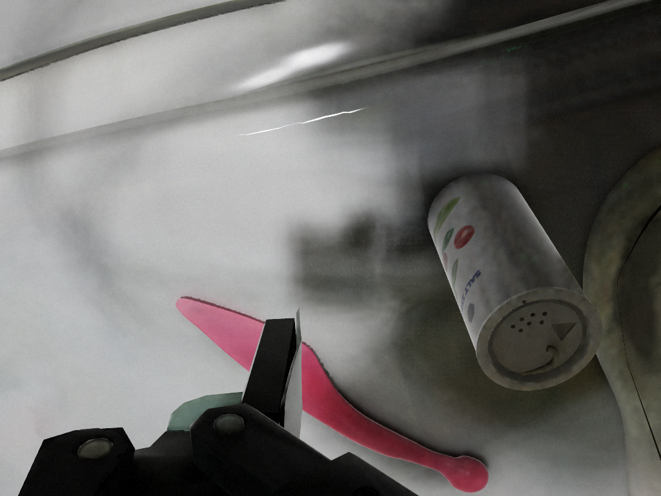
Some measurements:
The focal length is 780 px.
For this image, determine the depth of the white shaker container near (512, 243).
10.7 inches
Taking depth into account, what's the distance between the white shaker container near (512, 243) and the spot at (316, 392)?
5.4 inches
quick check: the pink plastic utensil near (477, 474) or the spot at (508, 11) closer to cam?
the spot at (508, 11)
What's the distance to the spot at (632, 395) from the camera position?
14.6 inches
